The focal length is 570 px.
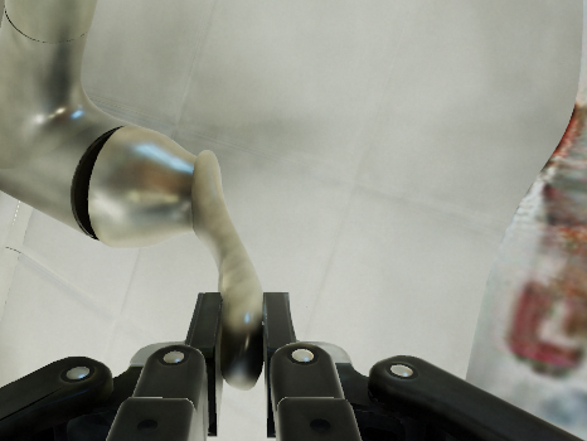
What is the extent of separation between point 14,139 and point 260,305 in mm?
146

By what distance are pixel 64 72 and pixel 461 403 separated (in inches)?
7.16

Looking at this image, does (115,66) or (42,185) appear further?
(115,66)

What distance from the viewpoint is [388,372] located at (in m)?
0.112

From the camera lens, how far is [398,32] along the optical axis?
9.40 inches

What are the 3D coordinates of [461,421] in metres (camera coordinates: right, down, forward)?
(0.028, 0.033, 0.099)

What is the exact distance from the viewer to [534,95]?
20.9 centimetres

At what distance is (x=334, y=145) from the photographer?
0.819 feet

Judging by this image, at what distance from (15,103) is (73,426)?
0.158 m

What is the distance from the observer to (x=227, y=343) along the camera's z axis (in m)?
0.139

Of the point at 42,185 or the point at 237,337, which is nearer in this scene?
the point at 237,337

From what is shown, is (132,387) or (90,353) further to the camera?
(90,353)

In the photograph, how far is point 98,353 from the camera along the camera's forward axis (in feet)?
1.038

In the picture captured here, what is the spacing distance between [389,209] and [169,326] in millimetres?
131

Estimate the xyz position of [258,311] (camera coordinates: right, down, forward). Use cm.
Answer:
(-0.9, 2.3, 14.4)

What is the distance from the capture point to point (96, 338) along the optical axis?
0.319 metres

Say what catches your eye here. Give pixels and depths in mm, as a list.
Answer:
- faucet [48, 108]: 220 mm

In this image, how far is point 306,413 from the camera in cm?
8.9
